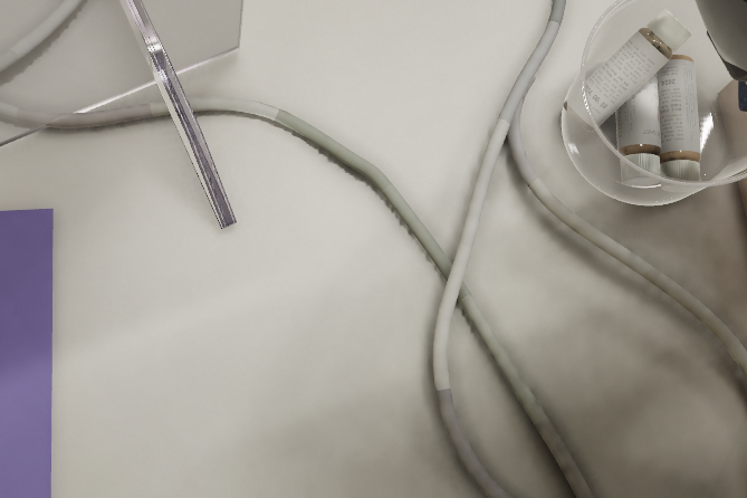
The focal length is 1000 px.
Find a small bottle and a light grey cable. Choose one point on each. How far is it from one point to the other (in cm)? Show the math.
Small bottle: at (683, 123), depth: about 57.0 cm
Light grey cable: at (554, 438), depth: about 53.1 cm
Gap in the image plane: about 18.7 cm
Depth gap = 57.0 - 53.1 = 3.9 cm
Total distance = sqrt(gap in the image plane^2 + depth gap^2) = sqrt(18.7^2 + 3.9^2) = 19.1 cm
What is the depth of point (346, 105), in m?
0.59
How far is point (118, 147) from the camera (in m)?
0.58
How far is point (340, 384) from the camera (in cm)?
54.3
